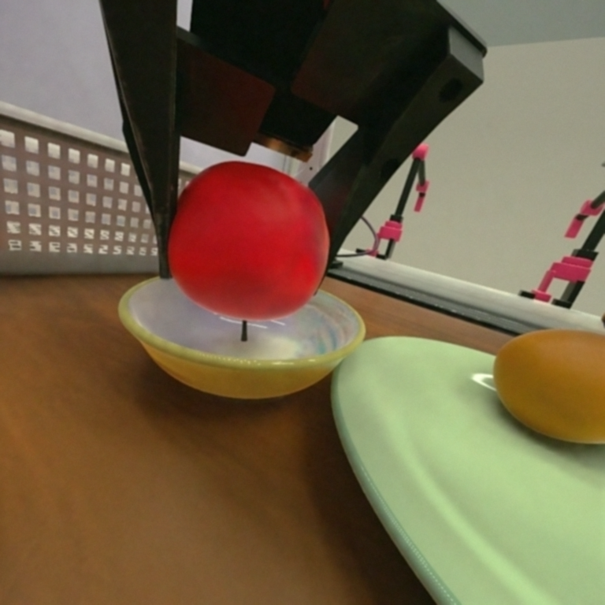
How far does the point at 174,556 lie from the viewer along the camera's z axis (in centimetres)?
6.5

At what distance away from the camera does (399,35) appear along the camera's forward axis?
91mm

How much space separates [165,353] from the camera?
8.7 centimetres

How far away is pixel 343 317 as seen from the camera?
0.156m

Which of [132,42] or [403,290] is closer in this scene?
[132,42]

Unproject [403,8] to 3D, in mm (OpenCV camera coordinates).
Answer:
(33, -95, 84)

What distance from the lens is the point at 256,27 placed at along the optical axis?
0.099 m

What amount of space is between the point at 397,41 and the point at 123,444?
0.565 ft

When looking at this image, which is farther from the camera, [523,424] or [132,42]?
[523,424]

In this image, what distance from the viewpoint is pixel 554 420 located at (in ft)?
0.387

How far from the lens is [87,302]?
182mm

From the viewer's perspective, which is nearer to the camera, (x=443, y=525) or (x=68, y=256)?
(x=443, y=525)

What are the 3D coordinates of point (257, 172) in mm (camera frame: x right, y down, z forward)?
(-18, -51, 101)

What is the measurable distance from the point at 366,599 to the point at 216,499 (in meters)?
0.047

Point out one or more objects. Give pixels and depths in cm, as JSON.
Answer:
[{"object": "red round fruit", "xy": [261, 232], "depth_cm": 9.5}]

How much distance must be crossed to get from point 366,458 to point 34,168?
481 millimetres

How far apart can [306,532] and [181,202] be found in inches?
4.77

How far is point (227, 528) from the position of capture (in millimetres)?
73
